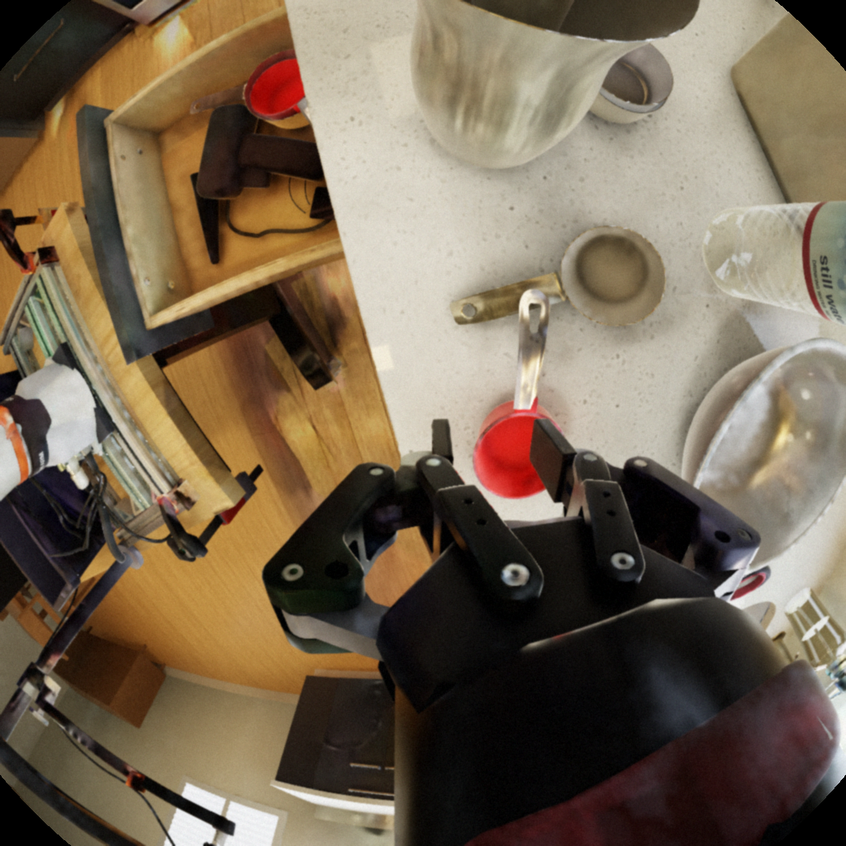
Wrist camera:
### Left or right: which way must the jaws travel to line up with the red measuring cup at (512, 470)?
right

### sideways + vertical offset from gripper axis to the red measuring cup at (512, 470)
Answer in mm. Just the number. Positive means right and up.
+35, -65

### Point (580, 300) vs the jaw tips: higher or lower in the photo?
higher

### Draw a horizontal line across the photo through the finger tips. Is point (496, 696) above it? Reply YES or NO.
NO

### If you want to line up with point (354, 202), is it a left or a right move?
left

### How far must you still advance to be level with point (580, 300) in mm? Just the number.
59

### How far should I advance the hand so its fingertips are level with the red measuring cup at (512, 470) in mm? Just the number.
78

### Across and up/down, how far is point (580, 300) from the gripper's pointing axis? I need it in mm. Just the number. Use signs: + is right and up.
+63, +59

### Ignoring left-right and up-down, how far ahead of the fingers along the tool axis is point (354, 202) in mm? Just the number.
86

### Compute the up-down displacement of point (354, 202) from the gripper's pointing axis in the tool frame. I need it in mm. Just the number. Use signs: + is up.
+116

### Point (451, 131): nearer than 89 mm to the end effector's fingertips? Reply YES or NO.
NO

